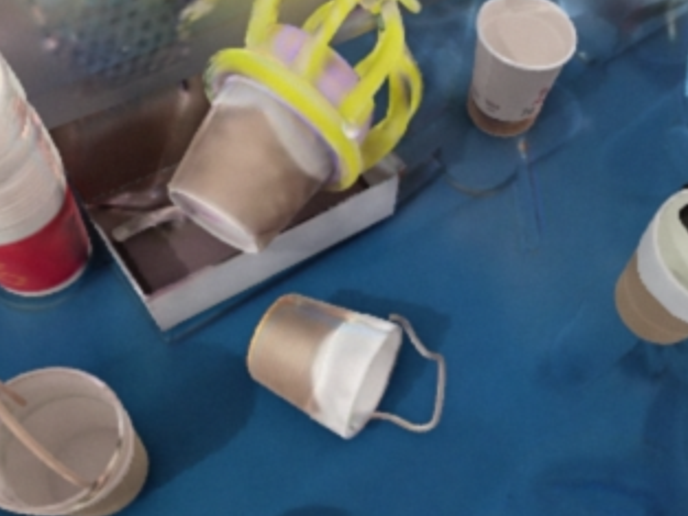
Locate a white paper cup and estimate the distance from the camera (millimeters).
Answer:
(515, 71), 432 millimeters

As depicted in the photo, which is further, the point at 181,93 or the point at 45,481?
the point at 181,93

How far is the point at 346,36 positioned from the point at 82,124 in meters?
0.21

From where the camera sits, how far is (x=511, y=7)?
465 mm

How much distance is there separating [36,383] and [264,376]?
10.5 centimetres

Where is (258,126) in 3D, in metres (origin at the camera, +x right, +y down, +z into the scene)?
(-0.039, -0.063, 0.349)

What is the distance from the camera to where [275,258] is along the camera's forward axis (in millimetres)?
413

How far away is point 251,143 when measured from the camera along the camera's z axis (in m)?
0.35

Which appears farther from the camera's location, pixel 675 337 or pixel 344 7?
pixel 344 7

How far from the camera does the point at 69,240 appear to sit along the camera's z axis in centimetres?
39.7

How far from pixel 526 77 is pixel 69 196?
28.5cm

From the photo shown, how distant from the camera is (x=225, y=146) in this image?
348 mm

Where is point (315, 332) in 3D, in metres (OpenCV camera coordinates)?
(-0.012, 0.041, 0.343)

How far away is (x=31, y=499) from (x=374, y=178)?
273 millimetres

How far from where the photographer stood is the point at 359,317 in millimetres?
351

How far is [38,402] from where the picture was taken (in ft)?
1.10

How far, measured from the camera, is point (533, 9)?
0.47 metres

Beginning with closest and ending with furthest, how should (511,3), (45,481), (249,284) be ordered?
(45,481)
(249,284)
(511,3)
